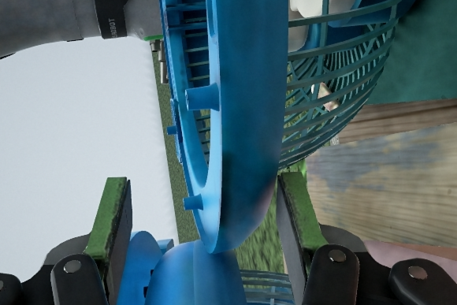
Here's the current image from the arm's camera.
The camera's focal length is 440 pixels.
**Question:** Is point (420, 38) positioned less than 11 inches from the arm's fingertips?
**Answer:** Yes.

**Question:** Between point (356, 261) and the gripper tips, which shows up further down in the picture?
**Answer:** In the picture, point (356, 261) appears further down.

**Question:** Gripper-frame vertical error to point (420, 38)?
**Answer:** Move the gripper 40 millimetres up.

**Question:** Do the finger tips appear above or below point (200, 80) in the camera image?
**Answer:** The finger tips appear below point (200, 80) in the camera image.

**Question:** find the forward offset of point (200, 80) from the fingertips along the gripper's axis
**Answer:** Something like 217 millimetres.

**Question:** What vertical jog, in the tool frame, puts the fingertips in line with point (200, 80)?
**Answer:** Go 43 millimetres down.

